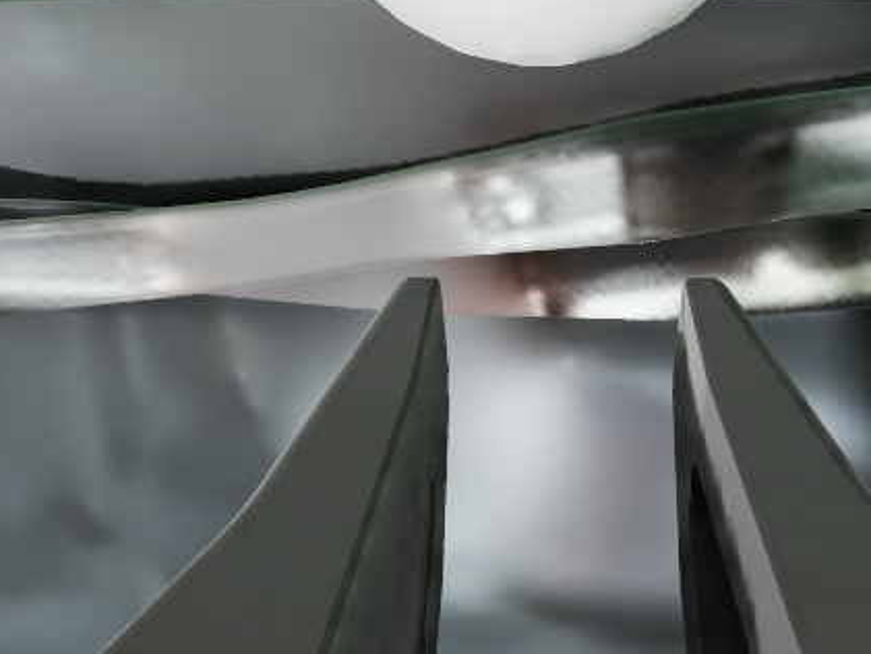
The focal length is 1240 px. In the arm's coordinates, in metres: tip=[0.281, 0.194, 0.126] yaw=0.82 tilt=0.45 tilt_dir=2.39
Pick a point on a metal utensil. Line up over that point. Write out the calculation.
Metal utensil: pixel (572, 222)
Spot straight below the gripper: (557, 97)
Offset right in the picture ≈ 0.002 m
Offset up in the picture ≈ -0.012 m
Picture right, in the arm's axes = (cos(yaw), sin(yaw)) = (cos(0.82), sin(0.82)) = (0.682, 0.731)
Picture up, in the arm's axes = (-sin(yaw), cos(yaw)) = (-0.731, 0.682)
Move = offset right × picture right + offset up × picture up = 0.002 × (0.682, 0.731) + (-0.012) × (-0.731, 0.682) = (0.010, -0.007) m
New position = tip + move = (0.281, 0.194) + (0.010, -0.007) = (0.291, 0.187) m
Distance to move = √(0.010² + (-0.007)²) = 0.012 m
Already lined up (within 0.02 m)? 0.012 < 0.02, so yes
